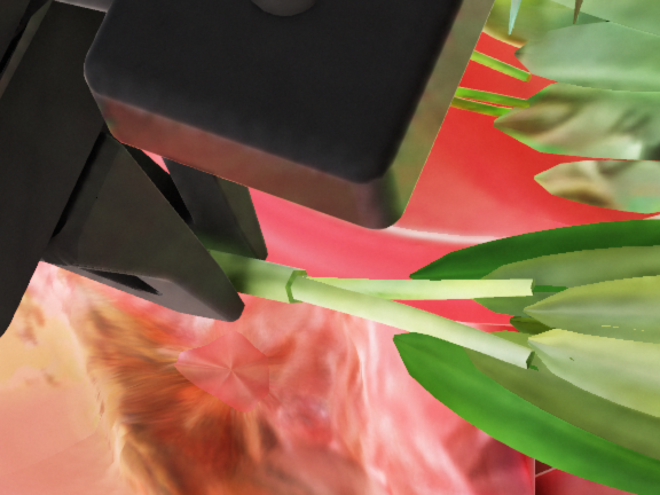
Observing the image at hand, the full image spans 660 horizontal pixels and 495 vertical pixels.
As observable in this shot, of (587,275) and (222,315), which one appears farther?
(222,315)

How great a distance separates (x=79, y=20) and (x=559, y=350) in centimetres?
9.1

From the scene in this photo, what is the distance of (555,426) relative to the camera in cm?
46.8

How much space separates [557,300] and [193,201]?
6.5 centimetres

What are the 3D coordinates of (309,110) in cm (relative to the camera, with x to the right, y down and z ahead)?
(-0.2, -1.7, 37.7)

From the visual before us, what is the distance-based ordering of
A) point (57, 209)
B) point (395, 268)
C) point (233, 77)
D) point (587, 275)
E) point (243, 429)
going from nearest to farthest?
point (233, 77)
point (57, 209)
point (587, 275)
point (395, 268)
point (243, 429)

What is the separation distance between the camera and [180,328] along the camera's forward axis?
76.3cm

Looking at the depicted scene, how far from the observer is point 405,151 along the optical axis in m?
0.381

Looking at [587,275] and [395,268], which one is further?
[395,268]

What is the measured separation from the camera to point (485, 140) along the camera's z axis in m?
0.709

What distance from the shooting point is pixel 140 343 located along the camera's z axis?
758 millimetres

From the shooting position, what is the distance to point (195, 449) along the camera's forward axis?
71.8 cm

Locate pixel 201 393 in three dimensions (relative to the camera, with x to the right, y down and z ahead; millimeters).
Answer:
(-31, 35, 741)

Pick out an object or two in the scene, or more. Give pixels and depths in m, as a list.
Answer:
- leafy shoot (625, 305): 0.468 m

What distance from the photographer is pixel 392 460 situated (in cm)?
68.2

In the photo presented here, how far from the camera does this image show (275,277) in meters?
0.507

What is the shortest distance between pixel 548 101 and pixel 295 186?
24.1cm

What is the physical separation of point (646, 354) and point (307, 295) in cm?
6.8
